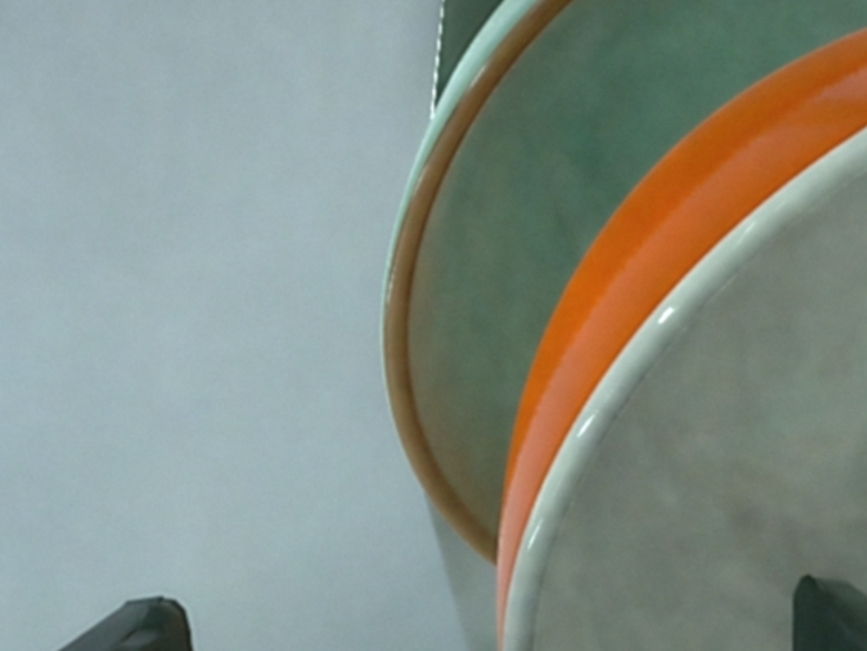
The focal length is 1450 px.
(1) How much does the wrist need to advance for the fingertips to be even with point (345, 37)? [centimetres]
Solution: 16.3
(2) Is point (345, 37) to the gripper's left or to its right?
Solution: left
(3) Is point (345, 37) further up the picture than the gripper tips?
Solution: yes
